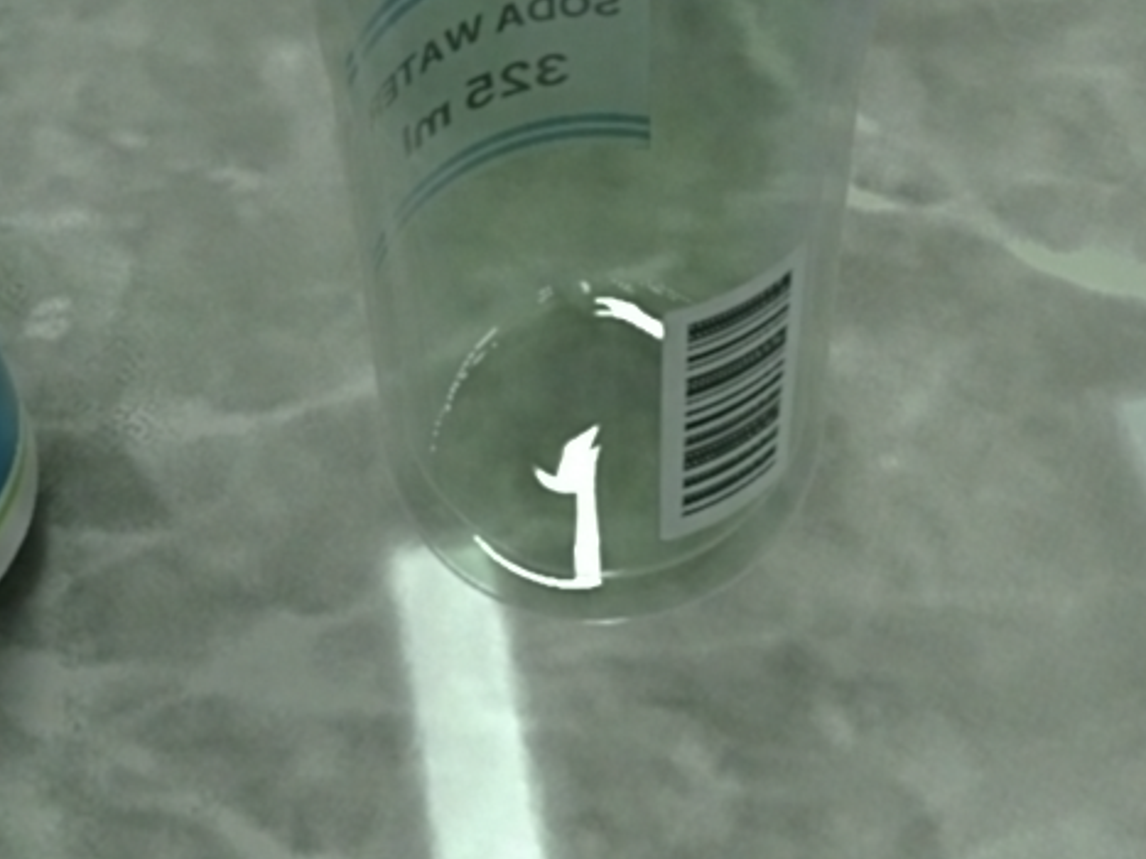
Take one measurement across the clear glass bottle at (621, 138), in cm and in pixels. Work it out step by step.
Actual span ≈ 5.6 cm
Edges: (339, 138), (853, 138)
Span in the image = 853 - 339 = 514 px
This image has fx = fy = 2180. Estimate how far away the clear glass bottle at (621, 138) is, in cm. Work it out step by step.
Distance = focal length * actual span / span in the image = 2180 * 5.6 / 514 = 23.8 cm
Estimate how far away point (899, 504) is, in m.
0.310
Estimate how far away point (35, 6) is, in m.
0.368
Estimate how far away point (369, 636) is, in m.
0.293
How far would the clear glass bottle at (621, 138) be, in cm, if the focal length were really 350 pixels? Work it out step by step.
Distance = focal length * actual span / span in the image = 350 * 5.6 / 514 = 3.8 cm
